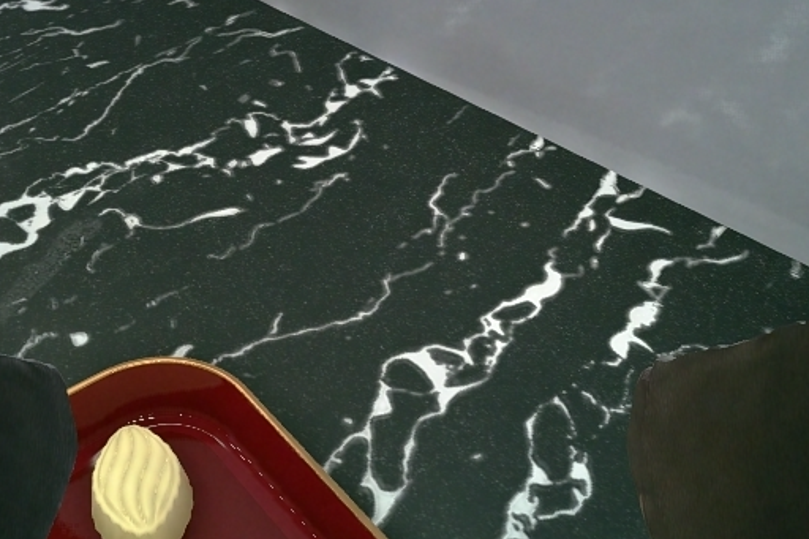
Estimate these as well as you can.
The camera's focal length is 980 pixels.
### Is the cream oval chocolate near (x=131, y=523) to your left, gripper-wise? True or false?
true

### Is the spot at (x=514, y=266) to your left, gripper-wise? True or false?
false

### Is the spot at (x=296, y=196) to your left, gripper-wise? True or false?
true

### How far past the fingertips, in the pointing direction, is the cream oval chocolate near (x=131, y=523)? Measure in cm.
9 centimetres

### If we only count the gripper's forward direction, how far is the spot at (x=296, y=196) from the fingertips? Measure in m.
0.25 metres

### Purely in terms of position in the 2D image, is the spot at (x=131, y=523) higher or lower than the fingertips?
lower

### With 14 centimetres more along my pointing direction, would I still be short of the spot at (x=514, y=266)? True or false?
true

